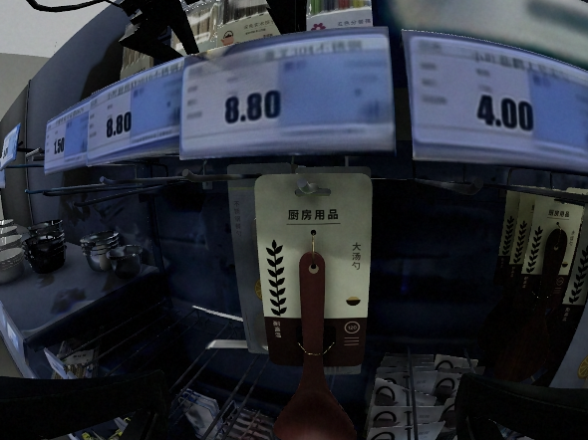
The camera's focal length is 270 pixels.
The lateral move that lines the hand up with the red ladle at (298, 259) is 0.9 cm left.
The lateral move that lines the hand up with the brown rice paddle at (547, 286) is 26.0 cm right.
The lateral move that lines the hand up with point (101, 200) is 24.9 cm left.
The lateral move that lines the hand up with point (517, 166) is 6.8 cm right.
The lateral move that lines the hand up with point (525, 104) is 7.2 cm right.
The up/down move of the end effector in its own frame that lines it up with the red ladle at (298, 259) is 2.4 cm up.
Along the tool axis, the brown rice paddle at (547, 286) sits beyond the tool tip by 16.1 cm.
